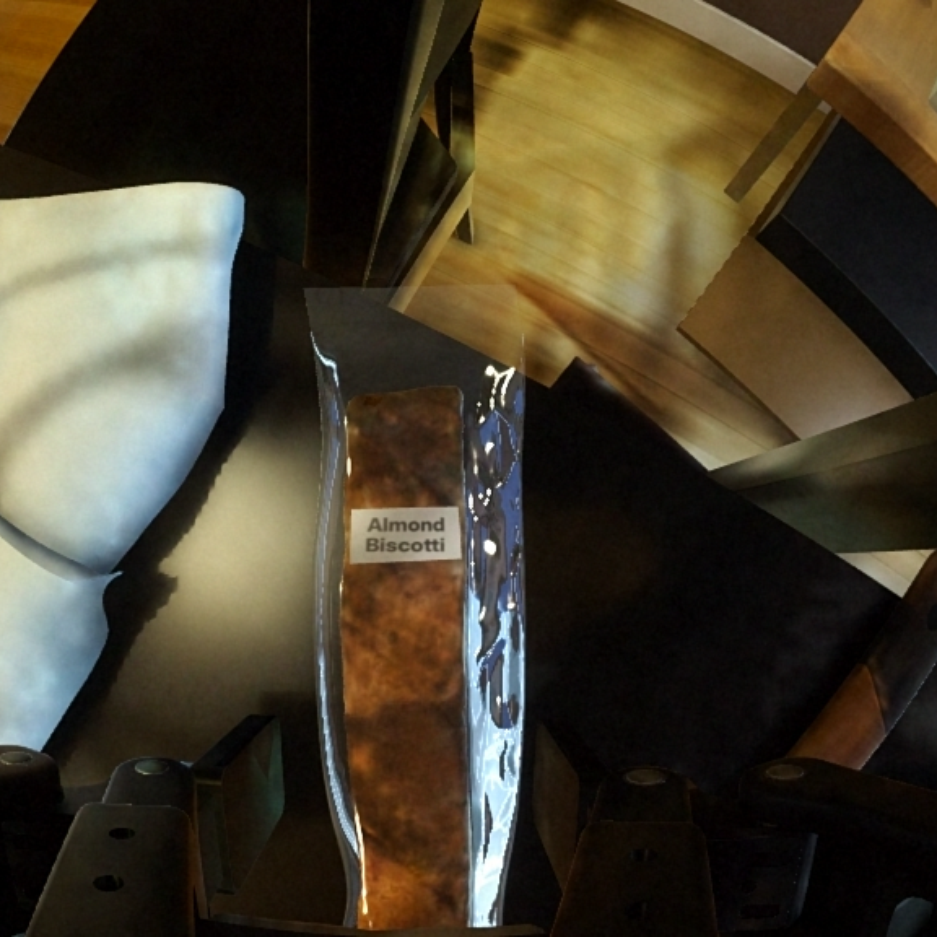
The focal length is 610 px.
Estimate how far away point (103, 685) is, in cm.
13.1
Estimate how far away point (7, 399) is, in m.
0.112
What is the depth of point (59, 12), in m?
1.065
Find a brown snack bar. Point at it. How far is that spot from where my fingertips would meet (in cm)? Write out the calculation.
Where the fingertips would meet: pixel (407, 761), depth ≈ 11.4 cm
Brown snack bar: pixel (453, 560), depth ≈ 11.4 cm
Ahead = object depth - fingertip depth = 11.4 - 11.4 = 0.0 cm
Right of the fingertips ≈ 0.9 cm
Down from the fingertips ≈ -4.2 cm
Distance = sqrt(ahead^2 + right^2 + down^2) = sqrt(0.0^2 + 0.9^2 + (-4.2)^2) = 4.3 cm
